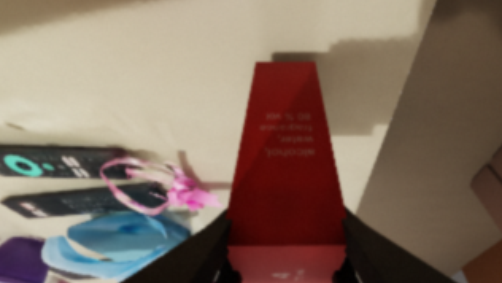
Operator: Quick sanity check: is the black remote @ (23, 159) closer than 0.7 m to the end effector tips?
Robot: Yes
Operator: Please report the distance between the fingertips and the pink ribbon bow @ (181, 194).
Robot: 0.209 m
